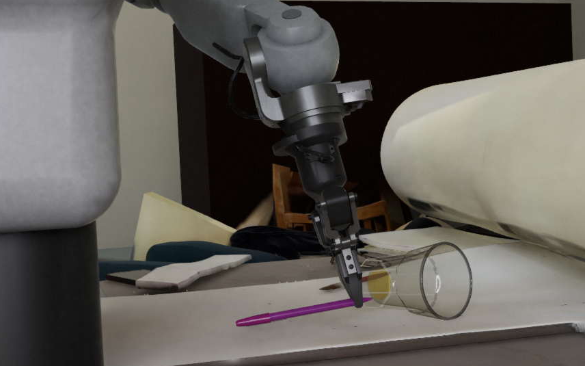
The camera is separated from the surface at (x=5, y=365) by 63.7 cm.
The picture puts the drinking glass @ (x=405, y=279) at a depth of 98.1 cm.
The segment joining the drinking glass @ (x=405, y=279) and the white slab @ (x=182, y=276) has a length of 50.5 cm.
